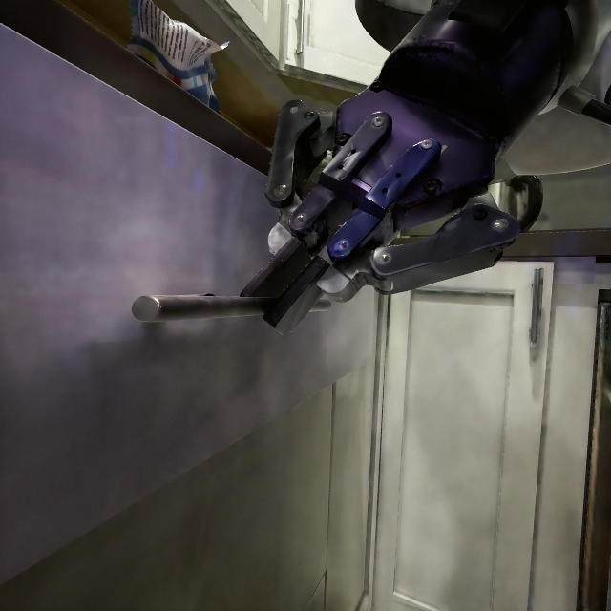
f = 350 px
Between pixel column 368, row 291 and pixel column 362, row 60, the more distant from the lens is pixel column 362, row 60.
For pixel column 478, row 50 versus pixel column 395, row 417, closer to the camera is pixel column 478, row 50.
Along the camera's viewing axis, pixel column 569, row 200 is 109.4 centimetres out.
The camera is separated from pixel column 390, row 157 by 15.9 centimetres.
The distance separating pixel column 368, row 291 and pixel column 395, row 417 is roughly 40.2 centimetres.
